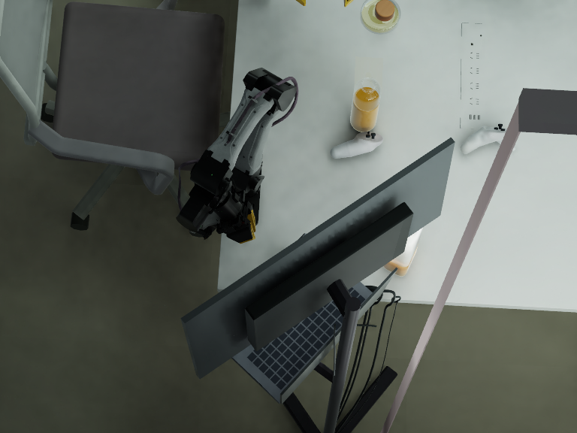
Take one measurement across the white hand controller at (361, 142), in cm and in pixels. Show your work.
Real span ~ 13.4 cm
Edges: (330, 151), (383, 137)
Apparent span = sqrt((383 - 330)**2 + (151 - 137)**2) = 55 px
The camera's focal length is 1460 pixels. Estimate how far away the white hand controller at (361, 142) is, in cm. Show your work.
Distance = focal length * real span / apparent span = 1460 * 13.4 / 55 = 355.7 cm
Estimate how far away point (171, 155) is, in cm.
385.8
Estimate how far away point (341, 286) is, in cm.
282.3
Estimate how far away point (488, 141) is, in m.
3.57
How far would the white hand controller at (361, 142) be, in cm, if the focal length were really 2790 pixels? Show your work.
Distance = focal length * real span / apparent span = 2790 * 13.4 / 55 = 679.7 cm
